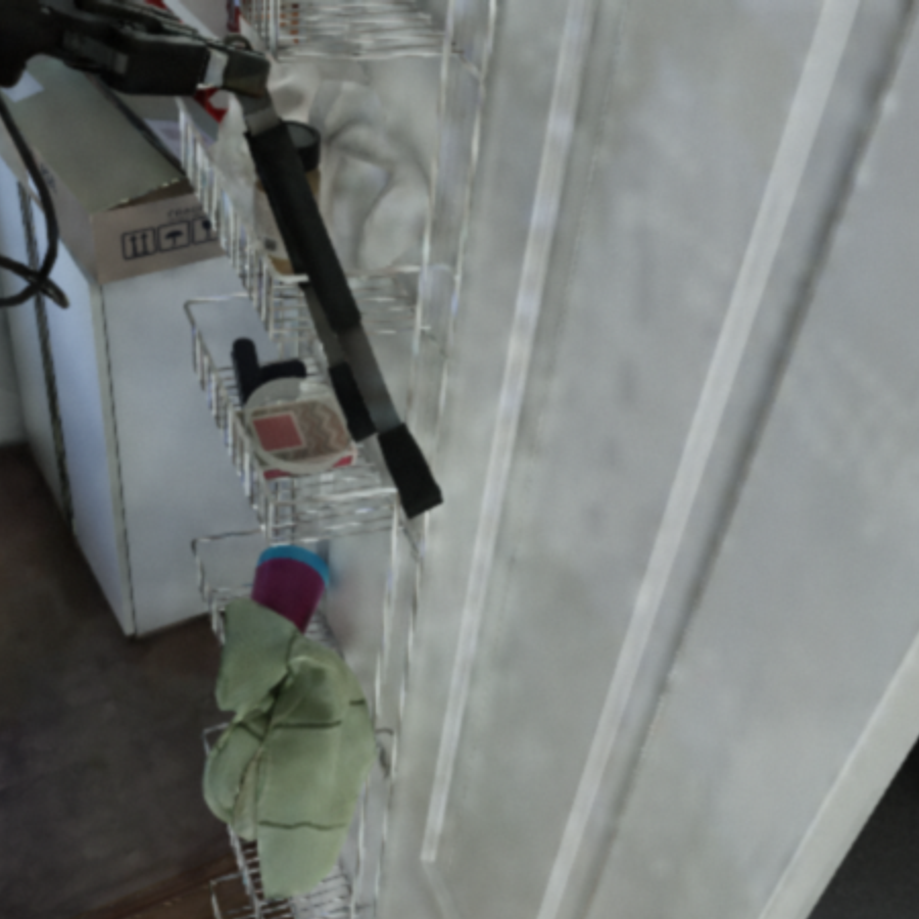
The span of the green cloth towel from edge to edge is 14.3 cm.
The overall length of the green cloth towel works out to 23.4 cm.
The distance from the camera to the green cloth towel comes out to 104.5 cm.
